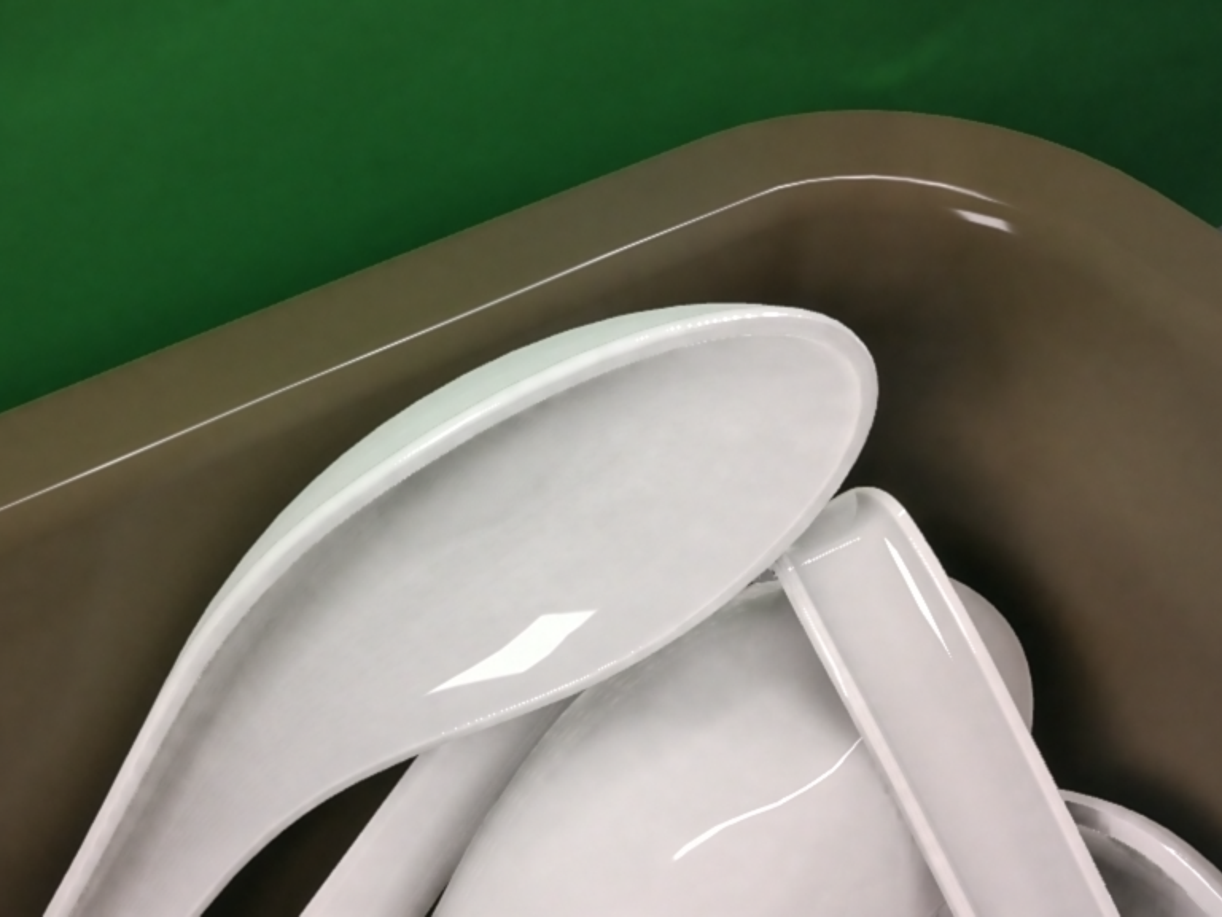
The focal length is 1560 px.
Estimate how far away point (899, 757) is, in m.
0.137
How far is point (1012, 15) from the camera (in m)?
0.213
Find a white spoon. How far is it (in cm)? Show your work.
Position in the image: (626, 432)
Opposite edges: (120, 767), (858, 339)
Span in pixels = sqrt((858 - 120)^2 + (767 - 339)^2) = 853 px
Real span ≈ 7.1 cm
Distance from the camera = focal length * real span / span in pixels = 1560 * 7.1 / 853 = 13.0 cm
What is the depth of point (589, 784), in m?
0.139
